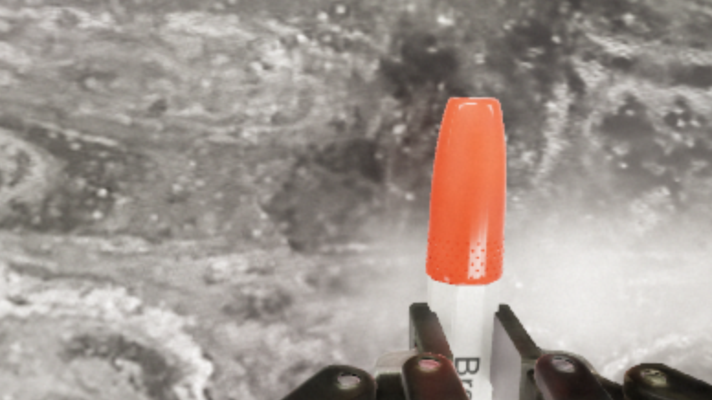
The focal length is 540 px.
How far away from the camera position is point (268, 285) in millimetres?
197

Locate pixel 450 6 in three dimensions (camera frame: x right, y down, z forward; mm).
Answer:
(31, -64, 179)

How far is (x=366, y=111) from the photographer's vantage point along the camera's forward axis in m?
0.18

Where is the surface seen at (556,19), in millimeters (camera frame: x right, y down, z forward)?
(68, -61, 180)

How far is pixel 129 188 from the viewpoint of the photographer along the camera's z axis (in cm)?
18.9

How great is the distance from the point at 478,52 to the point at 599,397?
0.386 ft

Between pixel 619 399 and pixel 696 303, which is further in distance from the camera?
pixel 696 303

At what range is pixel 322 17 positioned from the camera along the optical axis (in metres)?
0.18

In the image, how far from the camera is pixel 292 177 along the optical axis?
18.9 cm

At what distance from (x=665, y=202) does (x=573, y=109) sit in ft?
0.17

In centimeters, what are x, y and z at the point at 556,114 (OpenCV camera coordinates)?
(7.0, -3.0, 18.7)

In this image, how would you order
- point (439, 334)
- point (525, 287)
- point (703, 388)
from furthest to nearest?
point (525, 287) > point (439, 334) > point (703, 388)

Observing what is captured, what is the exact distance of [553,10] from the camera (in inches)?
7.07

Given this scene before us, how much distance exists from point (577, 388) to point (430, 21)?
0.12m

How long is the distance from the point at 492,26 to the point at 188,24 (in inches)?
3.93

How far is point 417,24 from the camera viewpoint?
18.0 cm

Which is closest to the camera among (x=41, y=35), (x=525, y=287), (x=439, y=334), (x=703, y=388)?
(x=703, y=388)

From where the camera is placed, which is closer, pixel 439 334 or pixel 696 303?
pixel 439 334

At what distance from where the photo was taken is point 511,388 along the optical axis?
0.14m

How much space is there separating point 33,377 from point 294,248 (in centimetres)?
10.6

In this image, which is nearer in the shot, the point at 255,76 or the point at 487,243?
the point at 487,243

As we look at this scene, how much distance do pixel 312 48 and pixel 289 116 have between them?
24 millimetres

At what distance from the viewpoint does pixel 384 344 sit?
20.3 centimetres
